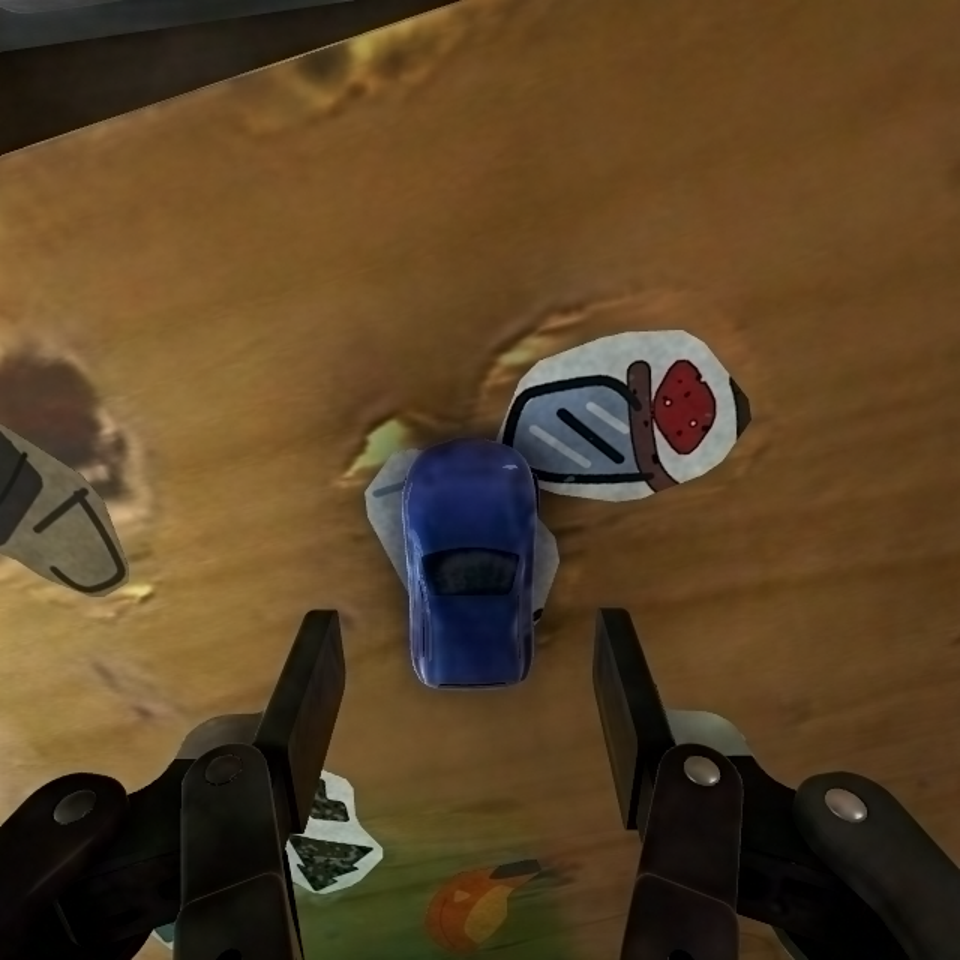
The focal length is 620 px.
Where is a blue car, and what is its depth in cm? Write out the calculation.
Position in the image: (458, 563)
Endpoints: (471, 438), (471, 689)
Size in pixels = 689 - 438 = 251 px
Real size ~ 6.3 cm
Depth = focal length * real size / size in pixels = 620 * 6.3 / 251 = 15.6 cm
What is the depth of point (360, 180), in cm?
12.5
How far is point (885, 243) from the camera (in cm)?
13.1
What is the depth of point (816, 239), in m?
0.131
